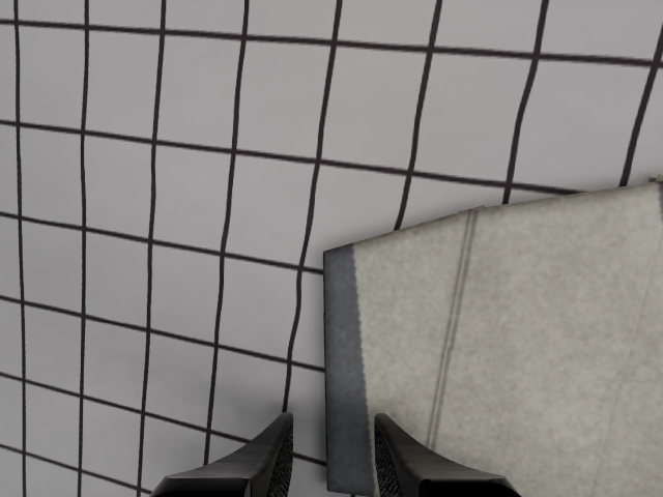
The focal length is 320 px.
In camera coordinates, point (56, 273) has a depth of 0.174 m.
The distance between the lens and point (77, 348) is 0.178 m.
As for point (259, 429) and point (477, 178), the farther away is point (259, 429).
A string stretched from point (77, 348) to point (259, 429) would measure 0.112 m.
The depth of point (145, 329) is 0.169 m.
A straight line from point (477, 178) to point (276, 371) would be 0.128 m long.
The depth of point (276, 371) is 0.158 m.
The camera sees point (7, 159) at a depth of 0.170 m.
